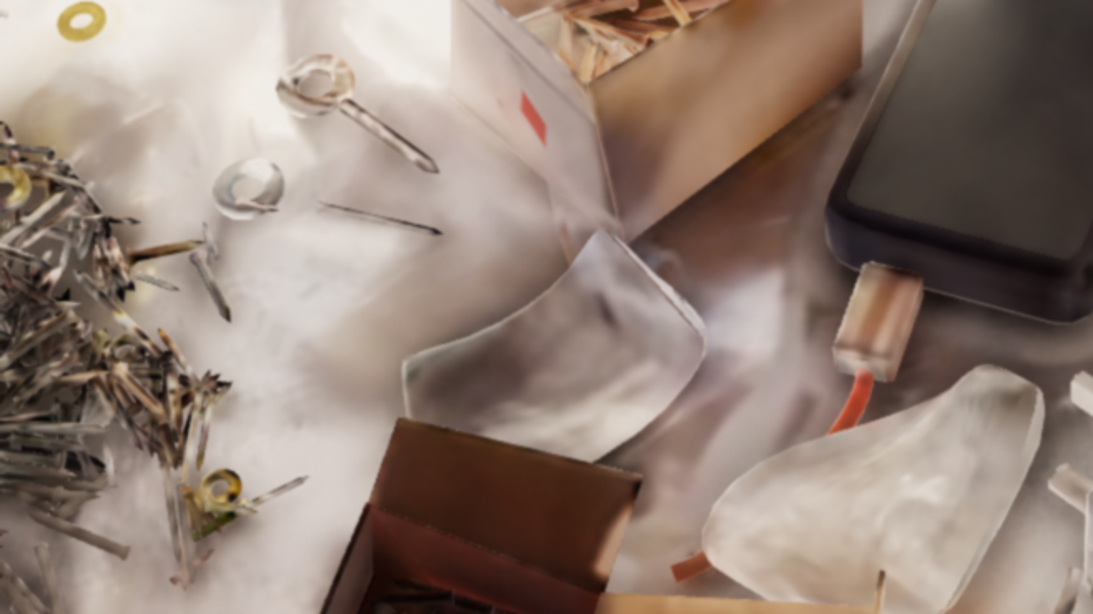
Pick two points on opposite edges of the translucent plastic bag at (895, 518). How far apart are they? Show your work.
Physical size ≈ 6.8 cm
Edge pixels: (742, 585), (1033, 459)
Size in pixels = sqrt((1033 - 742)^2 + (585 - 459)^2) = 317 px
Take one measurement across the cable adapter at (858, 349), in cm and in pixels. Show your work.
Physical size ≈ 1.5 cm
Edge pixels: (835, 341), (899, 363)
Size in pixels = sqrt((899 - 835)^2 + (363 - 341)^2) = 68 px
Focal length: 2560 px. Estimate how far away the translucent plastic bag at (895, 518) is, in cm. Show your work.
Depth = focal length * physical size / size in pixels = 2560 * 6.8 / 317 = 54.9 cm
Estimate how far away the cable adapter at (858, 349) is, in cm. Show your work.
Depth = focal length * physical size / size in pixels = 2560 * 1.5 / 68 = 56.5 cm
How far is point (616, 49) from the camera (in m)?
0.612
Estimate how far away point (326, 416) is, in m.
0.584
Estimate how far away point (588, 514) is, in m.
0.509
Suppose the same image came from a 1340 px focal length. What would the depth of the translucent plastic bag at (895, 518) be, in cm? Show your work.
Depth = focal length * physical size / size in pixels = 1340 * 6.8 / 317 = 28.7 cm
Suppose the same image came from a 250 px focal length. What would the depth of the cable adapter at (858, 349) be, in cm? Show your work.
Depth = focal length * physical size / size in pixels = 250 * 1.5 / 68 = 5.5 cm
